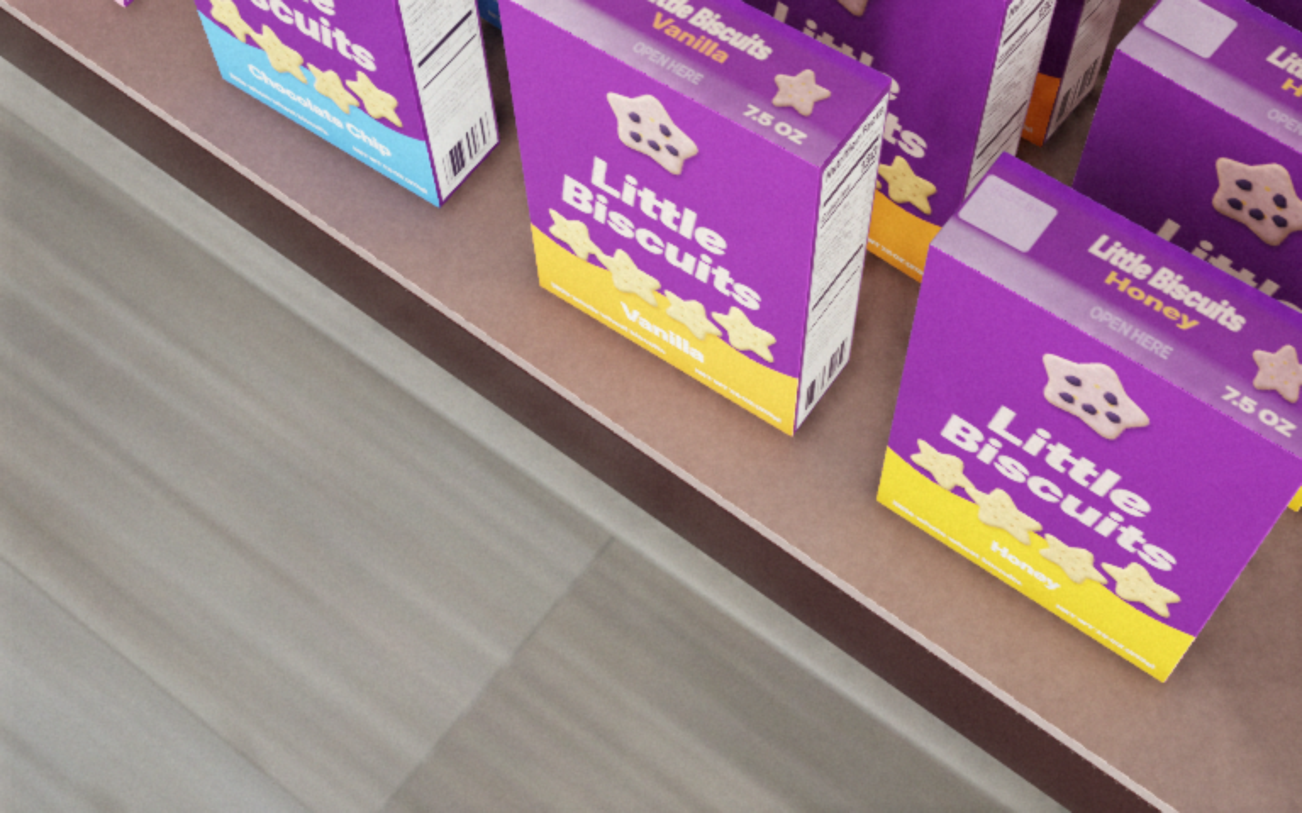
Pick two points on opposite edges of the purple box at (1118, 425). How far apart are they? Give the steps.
True size ≈ 13.3 cm
Opposite edges: (917, 298), (1274, 524)
Apparent size = √((1274 − 917)² + (524 − 298)²) = 423 px
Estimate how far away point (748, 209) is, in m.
0.61
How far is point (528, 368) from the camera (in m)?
0.76
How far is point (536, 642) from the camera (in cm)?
78.8
